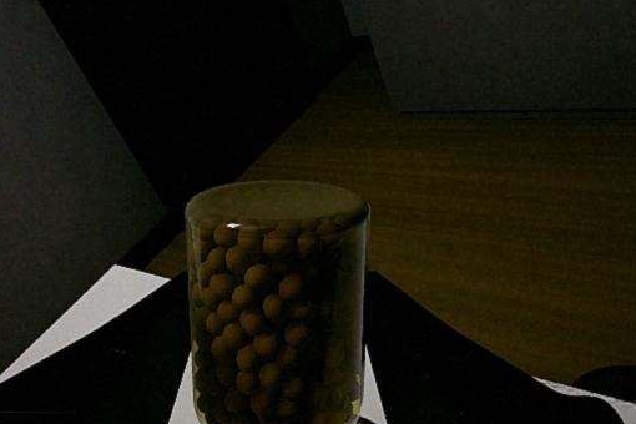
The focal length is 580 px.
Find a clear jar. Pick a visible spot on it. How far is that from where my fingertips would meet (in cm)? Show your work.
Where the fingertips would meet: at (286, 280), depth ≈ 16.9 cm
Clear jar: at (289, 242), depth ≈ 12.8 cm
Forward = object depth - fingertip depth = 12.8 - 16.9 = -4.1 cm
Right of the fingertips ≈ 0.1 cm
Down from the fingertips ≈ -1.4 cm
Straight-line distance = √(forward² + right² + down²) = √((-4.1)² + 0.1² + (-1.4)²) = 4.3 cm
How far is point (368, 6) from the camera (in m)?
1.807
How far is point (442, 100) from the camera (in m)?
1.877
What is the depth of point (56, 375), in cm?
10.6
